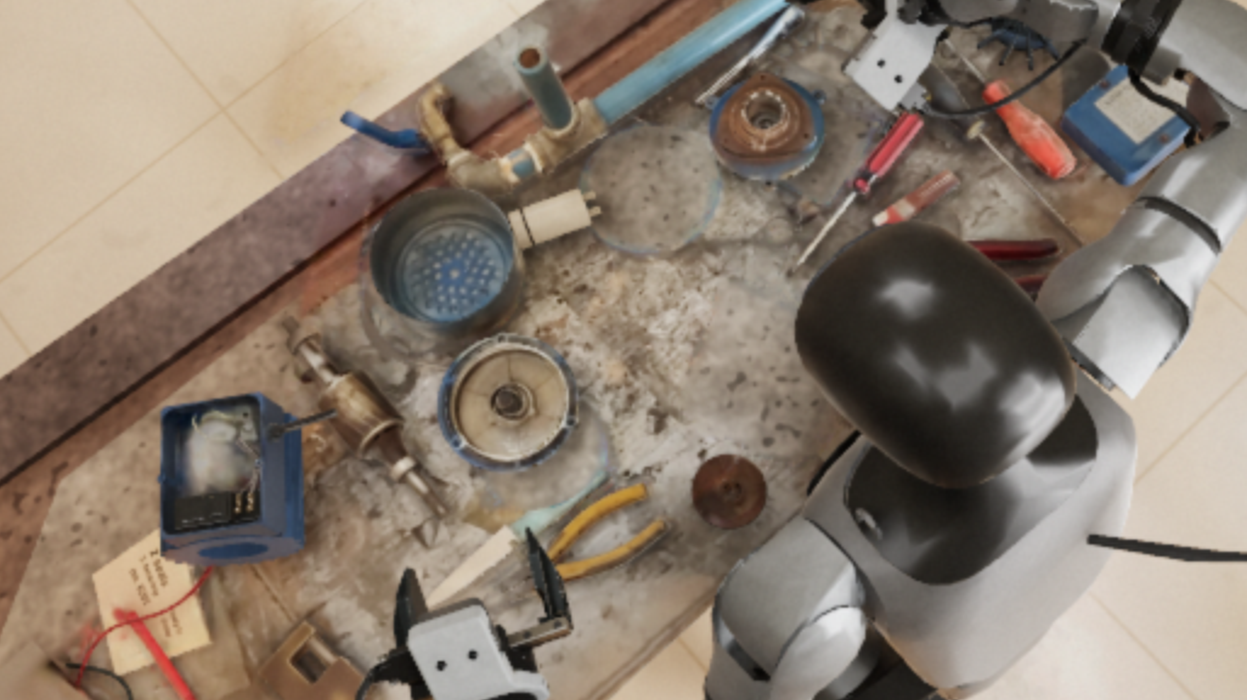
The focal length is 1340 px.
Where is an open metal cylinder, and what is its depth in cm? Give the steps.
Pixel: (463, 285)
Edge pixels: (392, 206), (502, 316)
Apparent size = sqrt((502 - 392)**2 + (316 - 206)**2) = 156 px
Physical size ~ 13.3 cm
Distance = focal length * physical size / apparent size = 1340 * 13.3 / 156 = 114.2 cm
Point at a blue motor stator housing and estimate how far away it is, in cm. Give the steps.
Pixel: (207, 463)
Edge pixels: (158, 478), (303, 478)
Apparent size = 303 - 158 = 145 px
Physical size ~ 10.7 cm
Distance = focal length * physical size / apparent size = 1340 * 10.7 / 145 = 98.9 cm
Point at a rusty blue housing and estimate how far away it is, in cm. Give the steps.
Pixel: (803, 134)
Edge pixels: (743, 177), (779, 77)
Apparent size = sqrt((779 - 743)**2 + (177 - 77)**2) = 106 px
Physical size ~ 9.5 cm
Distance = focal length * physical size / apparent size = 1340 * 9.5 / 106 = 120.1 cm
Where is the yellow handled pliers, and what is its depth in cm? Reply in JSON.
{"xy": [579, 572], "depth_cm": 104.1}
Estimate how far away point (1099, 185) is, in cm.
113.4
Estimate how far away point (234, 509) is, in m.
0.981
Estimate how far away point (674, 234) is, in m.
1.156
